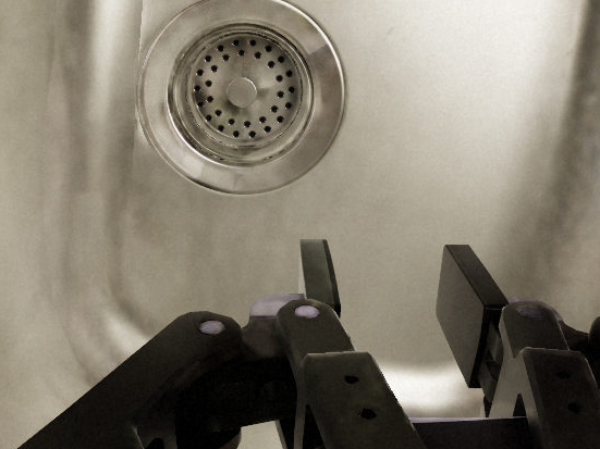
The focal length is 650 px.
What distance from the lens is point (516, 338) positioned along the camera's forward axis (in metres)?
0.116

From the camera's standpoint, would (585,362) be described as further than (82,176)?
No

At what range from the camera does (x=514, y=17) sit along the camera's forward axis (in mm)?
348

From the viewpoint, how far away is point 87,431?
8.7cm

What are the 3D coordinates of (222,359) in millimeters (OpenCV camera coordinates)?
(-14, 24, 113)

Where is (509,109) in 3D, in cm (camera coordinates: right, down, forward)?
(12.3, -6.7, 36.6)

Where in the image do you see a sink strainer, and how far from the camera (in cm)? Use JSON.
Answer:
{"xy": [240, 115], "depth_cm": 39.6}

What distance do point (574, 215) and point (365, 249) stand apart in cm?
13.2

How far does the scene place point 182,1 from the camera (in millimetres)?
346

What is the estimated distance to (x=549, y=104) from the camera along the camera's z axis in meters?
0.365

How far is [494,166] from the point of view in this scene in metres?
0.378

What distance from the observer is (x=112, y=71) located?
13.93 inches

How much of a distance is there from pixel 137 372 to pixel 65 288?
30.4 cm

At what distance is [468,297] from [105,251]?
0.294 metres

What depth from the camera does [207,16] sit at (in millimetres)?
350

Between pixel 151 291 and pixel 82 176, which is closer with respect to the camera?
pixel 82 176

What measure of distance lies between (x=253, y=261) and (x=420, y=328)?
4.63 inches
